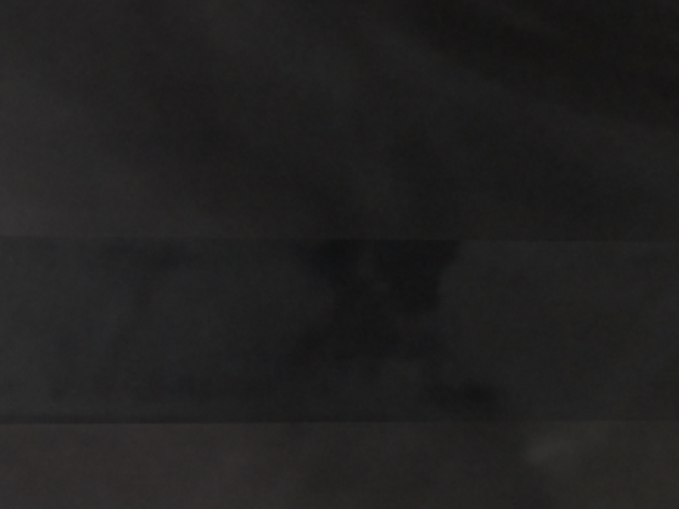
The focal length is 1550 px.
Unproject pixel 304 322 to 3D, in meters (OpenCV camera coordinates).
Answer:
(-0.004, 0.008, 0.179)

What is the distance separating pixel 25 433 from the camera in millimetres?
179

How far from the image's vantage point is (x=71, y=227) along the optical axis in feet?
0.58

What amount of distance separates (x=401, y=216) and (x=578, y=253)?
0.02 metres

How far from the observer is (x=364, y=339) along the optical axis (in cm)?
18.0

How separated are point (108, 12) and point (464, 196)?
44 millimetres

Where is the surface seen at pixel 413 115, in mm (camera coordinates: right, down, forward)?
(8, -16, 177)

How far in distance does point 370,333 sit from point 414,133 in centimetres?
2.4

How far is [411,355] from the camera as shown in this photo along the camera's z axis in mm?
180

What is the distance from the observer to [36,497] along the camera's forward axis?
0.591 ft

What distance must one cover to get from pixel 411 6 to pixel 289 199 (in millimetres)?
26

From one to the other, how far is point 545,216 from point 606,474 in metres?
0.03

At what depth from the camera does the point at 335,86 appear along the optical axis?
0.18m

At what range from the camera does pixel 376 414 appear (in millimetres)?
181

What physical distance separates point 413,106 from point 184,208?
0.093ft

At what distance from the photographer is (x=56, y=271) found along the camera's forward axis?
0.581 feet

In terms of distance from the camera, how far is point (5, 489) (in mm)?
180

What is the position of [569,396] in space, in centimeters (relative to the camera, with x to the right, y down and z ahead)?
(2.7, 1.7, 18.2)
